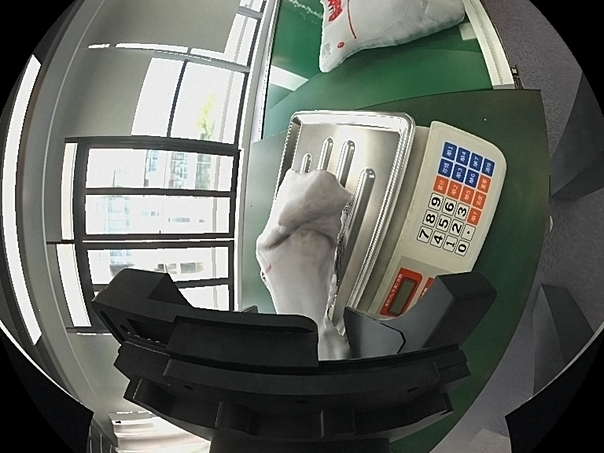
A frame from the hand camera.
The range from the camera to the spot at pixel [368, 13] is 27.7 cm.
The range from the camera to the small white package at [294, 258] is 23.0 cm.
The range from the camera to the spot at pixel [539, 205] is 13.8 cm.
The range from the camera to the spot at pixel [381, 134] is 22.5 cm.
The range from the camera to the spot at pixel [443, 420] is 19.6 cm.
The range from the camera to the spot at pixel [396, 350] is 6.9 cm.
